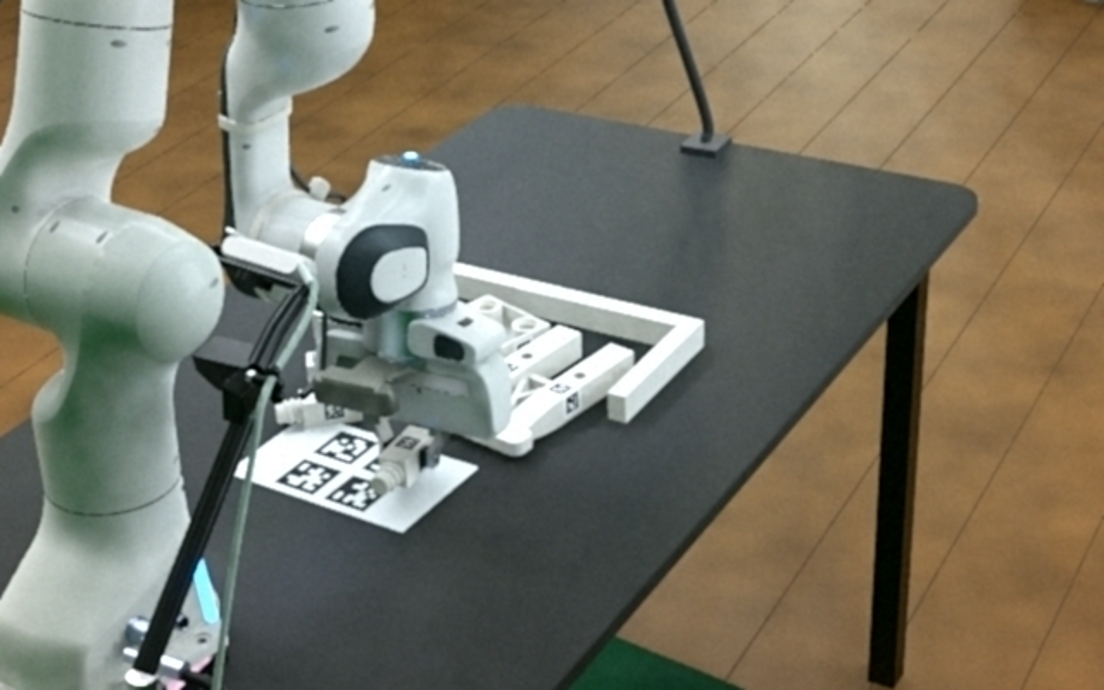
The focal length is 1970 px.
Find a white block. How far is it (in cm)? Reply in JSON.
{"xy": [414, 439], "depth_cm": 188.4}
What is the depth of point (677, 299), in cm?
221.6
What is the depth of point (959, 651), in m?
2.82
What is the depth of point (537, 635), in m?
1.69
